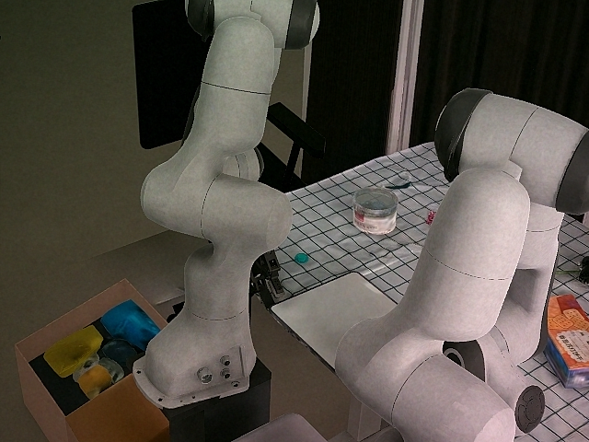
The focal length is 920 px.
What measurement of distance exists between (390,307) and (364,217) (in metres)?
0.266

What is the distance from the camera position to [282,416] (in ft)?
5.094

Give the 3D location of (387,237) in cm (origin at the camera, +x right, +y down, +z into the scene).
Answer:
(20.7, 3.6, 204.0)

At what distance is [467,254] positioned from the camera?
1027mm

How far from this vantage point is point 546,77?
7.855 feet

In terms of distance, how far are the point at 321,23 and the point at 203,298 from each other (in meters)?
1.689

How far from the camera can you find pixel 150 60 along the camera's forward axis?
2.548m

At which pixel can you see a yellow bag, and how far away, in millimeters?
(64, 366), 2450 millimeters

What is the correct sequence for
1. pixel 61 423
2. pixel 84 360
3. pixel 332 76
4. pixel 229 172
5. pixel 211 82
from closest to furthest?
1. pixel 211 82
2. pixel 229 172
3. pixel 61 423
4. pixel 84 360
5. pixel 332 76

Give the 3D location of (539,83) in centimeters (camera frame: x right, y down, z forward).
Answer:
(64.2, -36.0, 241.0)

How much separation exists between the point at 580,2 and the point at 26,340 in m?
1.679

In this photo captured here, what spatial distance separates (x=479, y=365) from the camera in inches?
52.36

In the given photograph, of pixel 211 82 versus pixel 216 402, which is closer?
pixel 211 82

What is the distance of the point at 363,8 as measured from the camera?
2712mm

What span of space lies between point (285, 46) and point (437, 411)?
680 mm

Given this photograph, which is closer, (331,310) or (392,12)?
(331,310)

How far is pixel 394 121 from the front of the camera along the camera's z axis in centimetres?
267.0

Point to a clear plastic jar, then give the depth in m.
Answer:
(366,222), 2.025 m

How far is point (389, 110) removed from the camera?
8.805 feet
